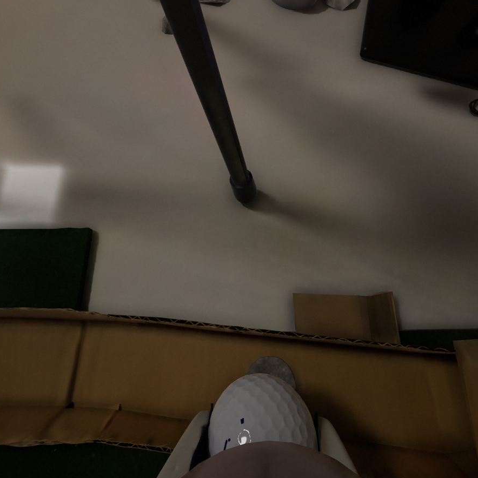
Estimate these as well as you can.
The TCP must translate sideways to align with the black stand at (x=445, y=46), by 22 cm right.
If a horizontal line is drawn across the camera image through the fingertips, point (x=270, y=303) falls above it.
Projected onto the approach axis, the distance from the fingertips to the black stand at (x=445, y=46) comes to 20 cm.
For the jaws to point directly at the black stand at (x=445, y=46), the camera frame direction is up.
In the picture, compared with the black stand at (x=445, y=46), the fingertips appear lower.
